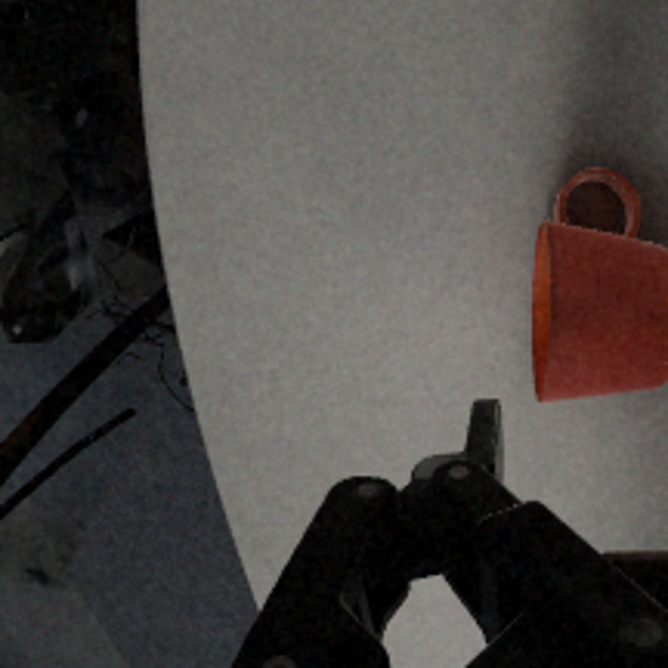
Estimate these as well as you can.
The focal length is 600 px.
depth of the red cup located at (620, 282)
Measure in inches. Round it. Around 6 inches.
Is the spot at pixel (524, 598) further away from the camera than the spot at pixel (159, 415)? No.
Depth comparison between the spot at pixel (477, 329) and the spot at pixel (561, 51): which is farther? The spot at pixel (477, 329).
Now find how far the red cup located at (620, 282) is from the spot at pixel (261, 153). Measure in inches. Round it. Around 6 inches.
